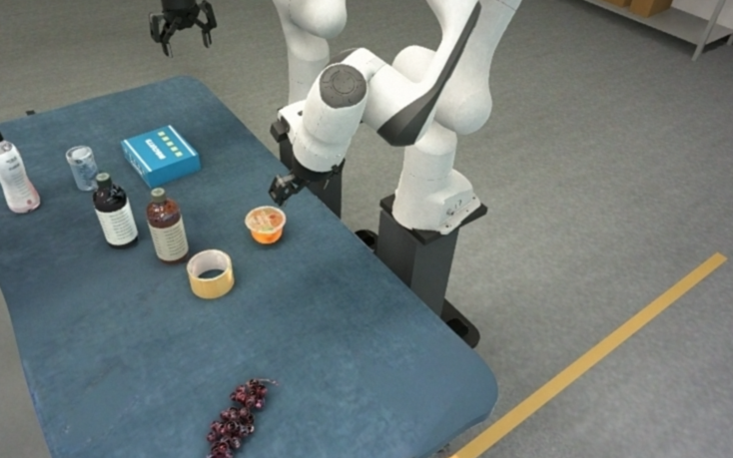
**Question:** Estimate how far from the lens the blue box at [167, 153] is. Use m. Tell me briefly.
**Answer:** I'd estimate 1.45 metres.

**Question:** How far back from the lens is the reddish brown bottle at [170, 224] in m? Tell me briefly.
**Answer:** That's 1.16 metres.

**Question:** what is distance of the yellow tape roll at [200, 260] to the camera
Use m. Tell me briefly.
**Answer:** It's roughly 1.20 metres from the lens.

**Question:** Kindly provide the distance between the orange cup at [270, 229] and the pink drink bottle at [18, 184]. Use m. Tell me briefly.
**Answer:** I get 0.59 metres.

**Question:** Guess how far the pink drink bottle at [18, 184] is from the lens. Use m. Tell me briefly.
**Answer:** Approximately 1.29 metres.

